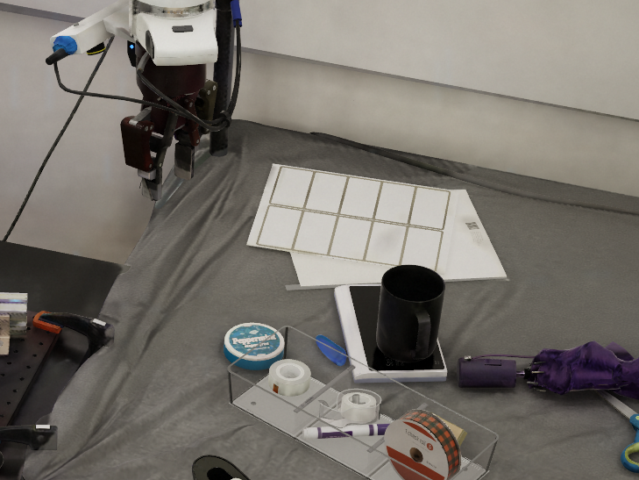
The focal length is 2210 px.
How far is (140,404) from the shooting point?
9.102 ft

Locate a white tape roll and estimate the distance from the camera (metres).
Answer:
(288, 388), 2.802 metres

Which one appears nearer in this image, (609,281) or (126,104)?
(609,281)

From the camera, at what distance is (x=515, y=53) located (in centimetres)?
318.6

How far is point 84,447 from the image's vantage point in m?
2.69

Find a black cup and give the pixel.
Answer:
(410, 342)

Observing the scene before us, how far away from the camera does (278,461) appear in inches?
106.73

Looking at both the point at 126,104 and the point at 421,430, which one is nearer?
the point at 421,430

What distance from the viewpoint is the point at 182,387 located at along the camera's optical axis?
9.192 feet

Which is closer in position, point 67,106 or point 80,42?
point 80,42

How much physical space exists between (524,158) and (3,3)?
0.82m

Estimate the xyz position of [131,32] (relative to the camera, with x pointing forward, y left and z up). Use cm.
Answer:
(225.6, 19.1, 21.1)

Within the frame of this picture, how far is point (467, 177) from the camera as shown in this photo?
326.5cm

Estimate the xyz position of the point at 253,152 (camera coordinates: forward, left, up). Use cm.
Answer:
(328.5, 9.8, 13.0)

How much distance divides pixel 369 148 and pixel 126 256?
0.48 meters

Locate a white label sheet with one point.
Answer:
(424, 220)

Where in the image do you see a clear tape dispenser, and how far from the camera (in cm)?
(361,411), 274.7 cm

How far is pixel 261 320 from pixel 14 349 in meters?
0.34

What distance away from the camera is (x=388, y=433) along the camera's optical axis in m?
2.67

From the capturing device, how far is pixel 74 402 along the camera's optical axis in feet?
9.00

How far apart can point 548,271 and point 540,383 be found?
0.29 m
